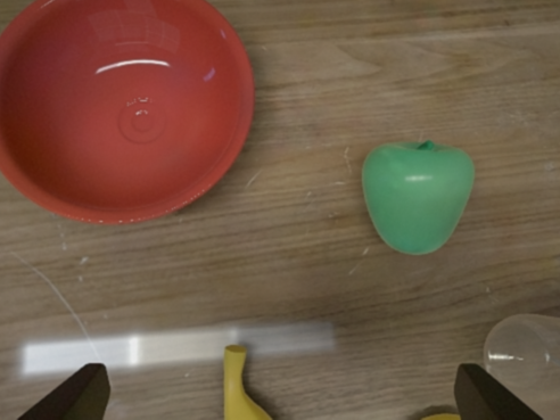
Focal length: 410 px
**Teleop here, how wide is the green apple so I can set the jaws, in cm?**
6.3 cm

**Of the two, the banana near <232, 386> and the red bowl, which is closest to the camera?**
the banana

